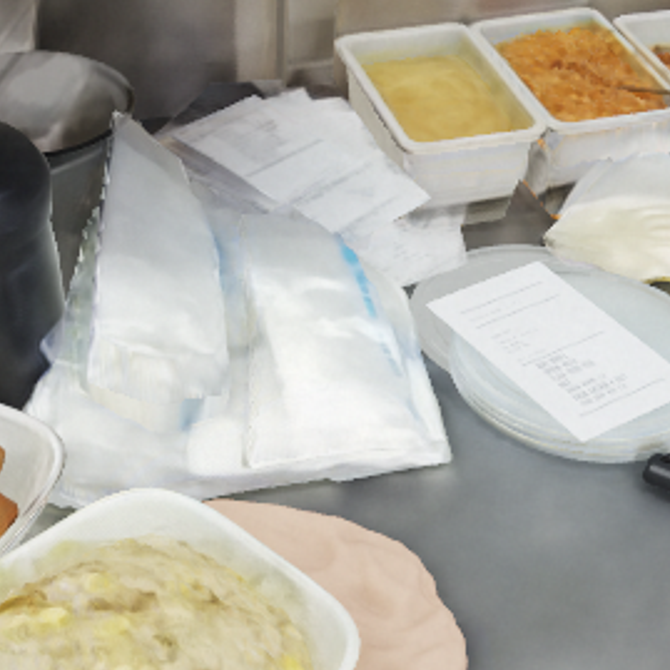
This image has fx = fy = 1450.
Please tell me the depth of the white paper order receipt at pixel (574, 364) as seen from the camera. 0.765 m from the camera.
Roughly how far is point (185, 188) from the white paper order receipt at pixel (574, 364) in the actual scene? About 0.226 m, straight-line.
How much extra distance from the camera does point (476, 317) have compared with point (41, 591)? The gap is 0.214 m.
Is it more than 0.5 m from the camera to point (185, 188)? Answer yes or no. Yes
